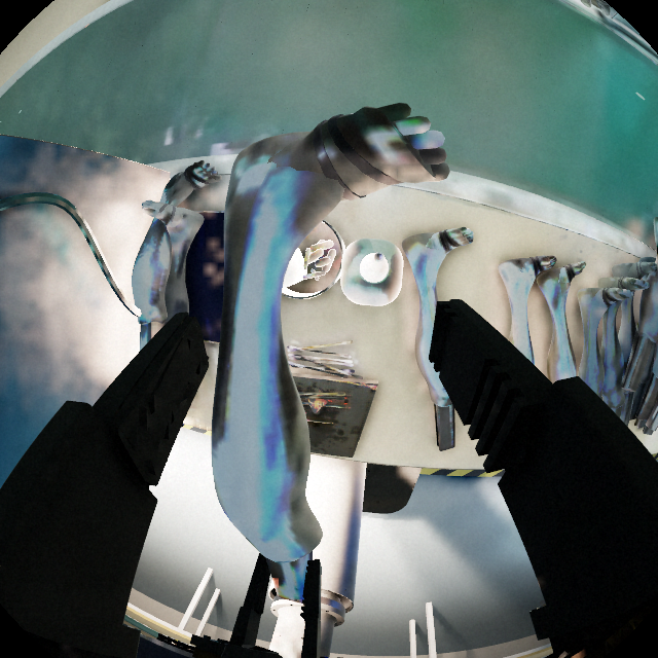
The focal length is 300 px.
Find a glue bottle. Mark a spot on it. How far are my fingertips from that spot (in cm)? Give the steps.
Where the fingertips would meet: pixel (319, 335), depth ≈ 6.9 cm
Glue bottle: pixel (358, 285), depth ≈ 24.2 cm
Ahead = object depth - fingertip depth = 24.2 - 6.9 = 17.3 cm
Right of the fingertips ≈ 2.6 cm
Down from the fingertips ≈ -3.8 cm
Distance = sqrt(ahead^2 + right^2 + down^2) = sqrt(17.3^2 + 2.6^2 + (-3.8)^2) = 17.9 cm
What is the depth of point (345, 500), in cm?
58.9
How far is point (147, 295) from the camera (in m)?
0.266
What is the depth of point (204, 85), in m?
0.271
